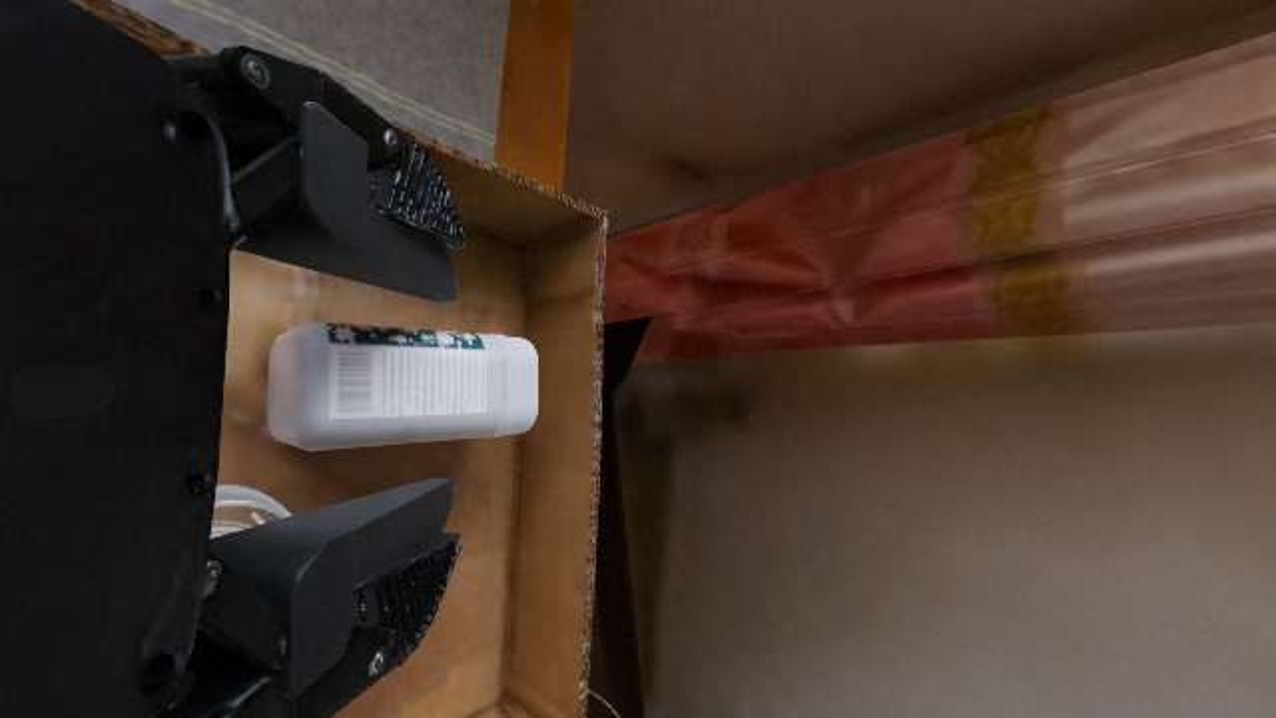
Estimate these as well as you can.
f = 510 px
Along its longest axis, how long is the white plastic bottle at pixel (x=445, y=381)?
Approximately 8.2 cm
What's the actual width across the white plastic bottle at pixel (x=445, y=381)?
Approximately 3.9 cm
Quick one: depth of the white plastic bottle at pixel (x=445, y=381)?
Approximately 18.1 cm
